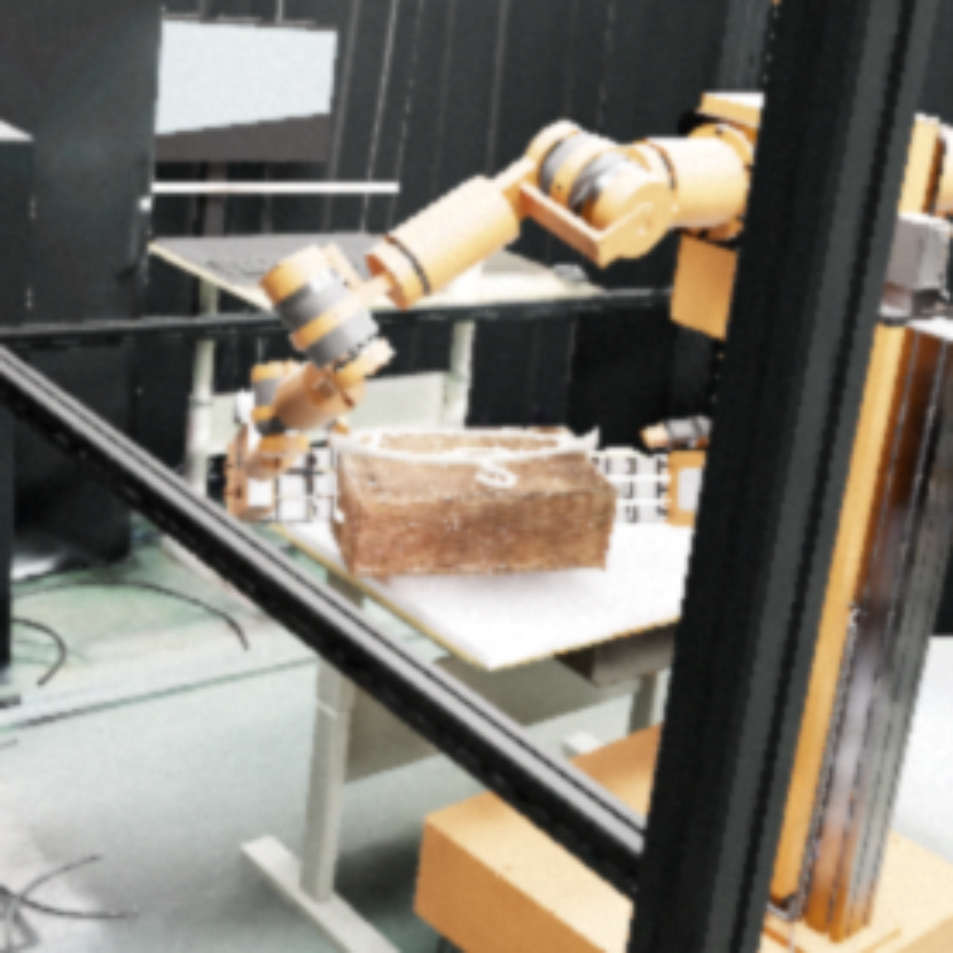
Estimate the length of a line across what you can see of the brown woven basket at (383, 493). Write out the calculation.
Physical span ≈ 16.3 cm
Edge pixels: (469, 464), (469, 573)
Span in the image = 573 − 464 = 109 px
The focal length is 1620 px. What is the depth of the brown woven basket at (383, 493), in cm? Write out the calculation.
Distance = focal length × physical span / span in the image = 1620 × 16.3 / 109 = 242.3 cm
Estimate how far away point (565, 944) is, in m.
2.168
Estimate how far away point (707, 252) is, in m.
2.054
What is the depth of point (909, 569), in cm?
203.0
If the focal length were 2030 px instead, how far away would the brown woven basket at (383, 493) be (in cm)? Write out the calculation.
Distance = focal length × physical span / span in the image = 2030 × 16.3 / 109 = 303.6 cm
